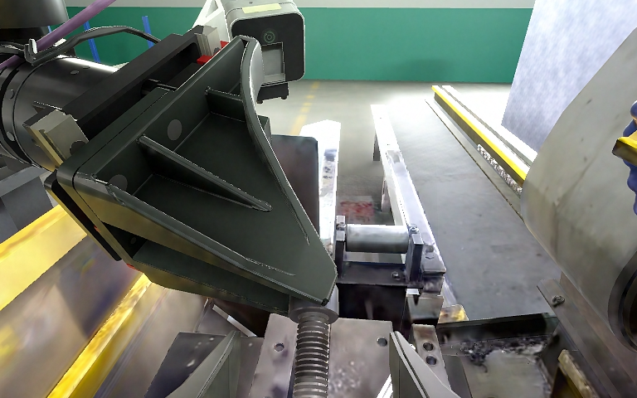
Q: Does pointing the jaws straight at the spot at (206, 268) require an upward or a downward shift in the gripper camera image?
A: up
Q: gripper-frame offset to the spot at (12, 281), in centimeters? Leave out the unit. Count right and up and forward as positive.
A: -23.8, -2.1, 15.2
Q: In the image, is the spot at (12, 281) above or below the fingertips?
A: above
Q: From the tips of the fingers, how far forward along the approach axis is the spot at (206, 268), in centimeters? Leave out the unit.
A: 2.0
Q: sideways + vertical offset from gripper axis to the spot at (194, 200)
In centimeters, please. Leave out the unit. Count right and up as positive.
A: -4.2, 5.4
